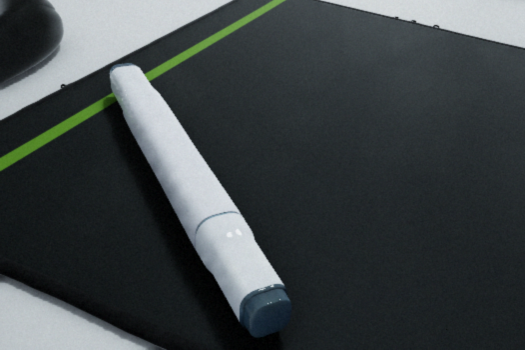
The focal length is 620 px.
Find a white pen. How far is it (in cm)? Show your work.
Location: (196, 198)
Edges: (157, 178), (198, 151)
Size in the image = √((198 - 157)² + (178 - 151)²) = 49 px
Actual size ≈ 1.6 cm
Depth = focal length · actual size / size in the image = 620 · 1.6 / 49 = 20.2 cm
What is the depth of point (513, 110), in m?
0.29
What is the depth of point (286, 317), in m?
0.16
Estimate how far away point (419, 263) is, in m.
0.20
